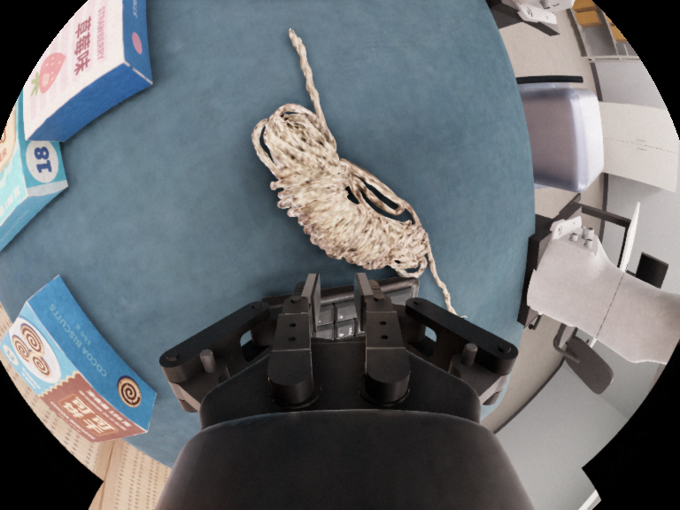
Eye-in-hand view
> Where along the depth axis is the beige rope hank near (301, 178), counting from the camera?
14.0 cm
> distance camera point (297, 65)
14.1 cm
> is point (440, 339) more distant from the lens than point (232, 187)
No
> Estimate how far from the lens point (415, 316) is.
10.5 cm
> What's the distance from my viewpoint to point (574, 162)?
28.6 cm
> how far is the beige rope hank near (301, 178) from point (278, 342) in real life
9.8 cm
> Out of point (278, 342) and point (246, 440), which is closer in?
Point (246, 440)
> For the log: distance between point (246, 440) and point (297, 65)?
20.0 cm
